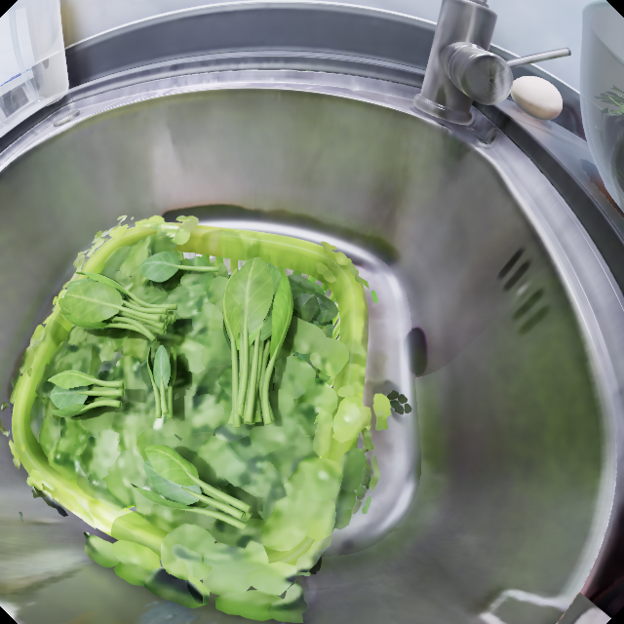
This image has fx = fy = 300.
the spot at x=603, y=422 distance from lens: 7 cm.
depth order the egg at x=549, y=107 vs the steel tap lever at x=481, y=80 - farther: The egg.
est. distance the egg at x=549, y=107 to the steel tap lever at x=481, y=80: 12 cm.
the spot at x=332, y=571 z distance from camera: 14 cm.
the spot at x=349, y=558-the spot at x=13, y=323 closer to camera: The spot at x=349, y=558.
